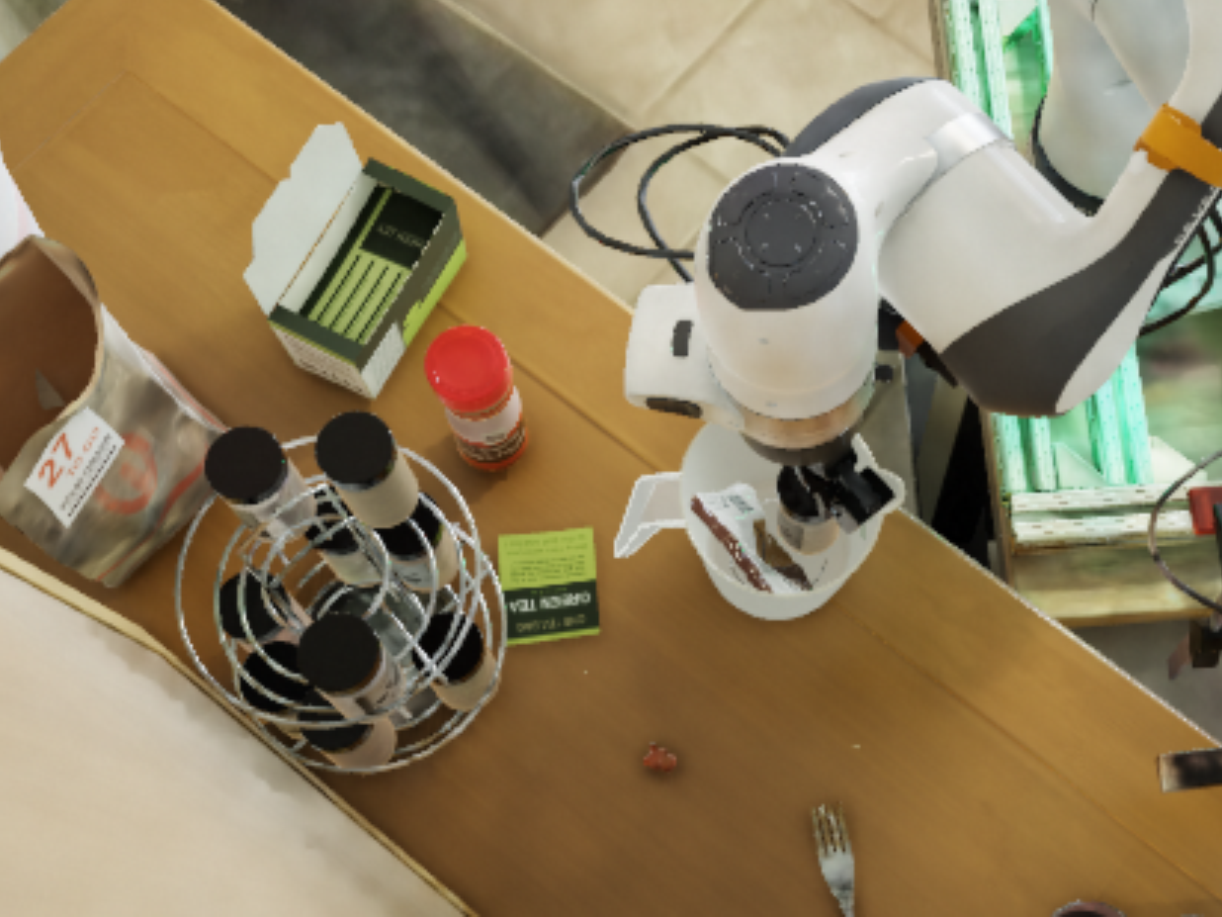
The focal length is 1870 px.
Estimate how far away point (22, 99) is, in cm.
140.8
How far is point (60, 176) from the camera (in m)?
1.384
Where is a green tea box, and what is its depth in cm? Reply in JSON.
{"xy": [354, 301], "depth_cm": 129.5}
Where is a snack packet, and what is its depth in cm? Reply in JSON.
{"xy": [757, 547], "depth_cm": 126.4}
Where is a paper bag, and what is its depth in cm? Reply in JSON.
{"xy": [10, 342], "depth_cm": 114.3}
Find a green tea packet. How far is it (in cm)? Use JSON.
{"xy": [529, 562], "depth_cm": 128.0}
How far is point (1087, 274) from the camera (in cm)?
85.1
